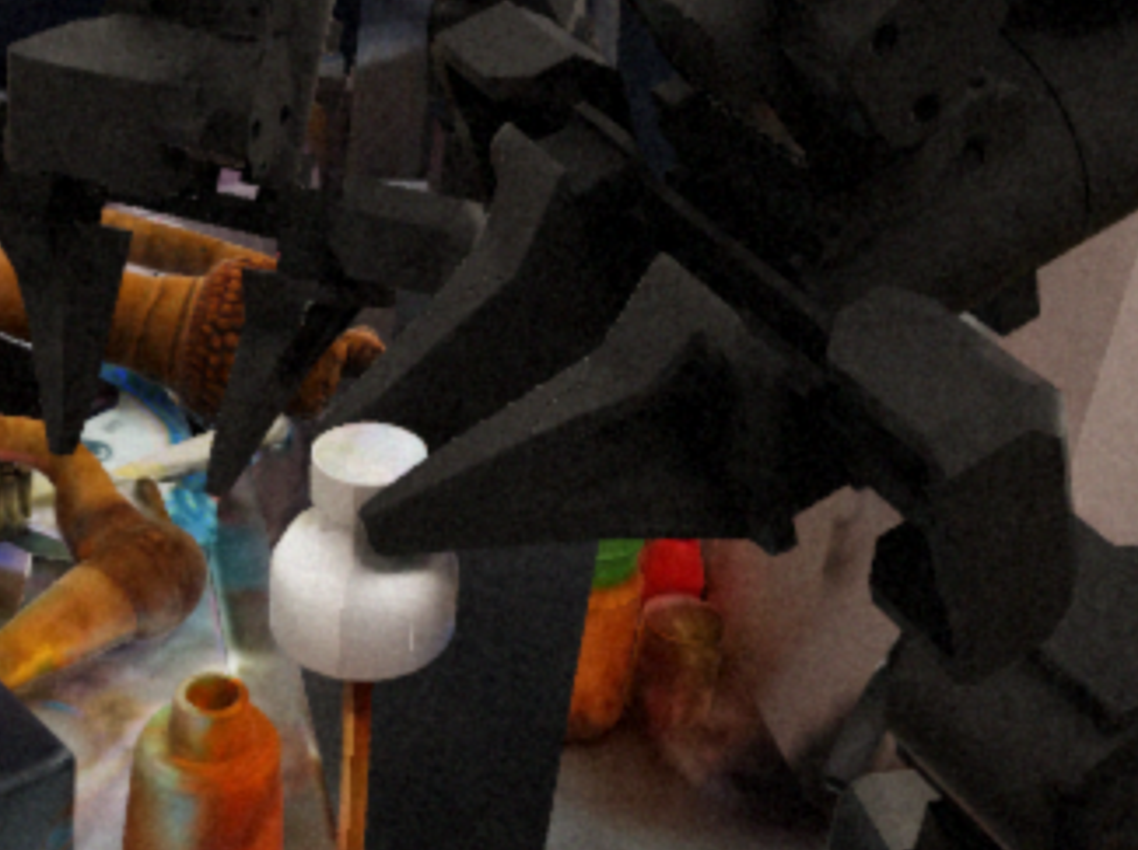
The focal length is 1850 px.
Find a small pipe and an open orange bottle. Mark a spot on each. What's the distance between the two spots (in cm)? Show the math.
Small pipe: at (117, 589), depth ≈ 65.7 cm
Open orange bottle: at (187, 823), depth ≈ 50.3 cm
Gap in the image plane ≈ 7.3 cm
Depth gap = 65.7 − 50.3 = 15.4 cm
Total distance = √(gap in the image plane² + depth gap²) = √(7.3² + 15.4²) = 17.0 cm
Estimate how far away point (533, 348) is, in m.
0.378
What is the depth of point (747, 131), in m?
0.360
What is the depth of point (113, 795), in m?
0.612
